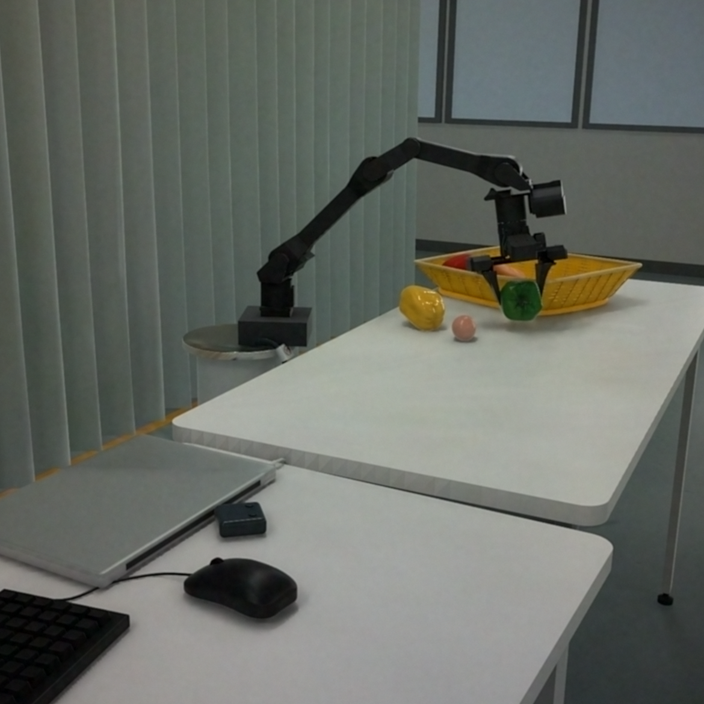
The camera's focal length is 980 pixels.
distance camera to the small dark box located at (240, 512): 107.3 centimetres
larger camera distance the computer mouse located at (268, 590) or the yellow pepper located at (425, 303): The yellow pepper
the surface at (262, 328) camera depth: 198.1 centimetres
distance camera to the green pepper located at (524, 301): 186.4 centimetres
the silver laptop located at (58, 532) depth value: 102.5 centimetres
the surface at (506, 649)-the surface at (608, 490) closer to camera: The surface at (506, 649)
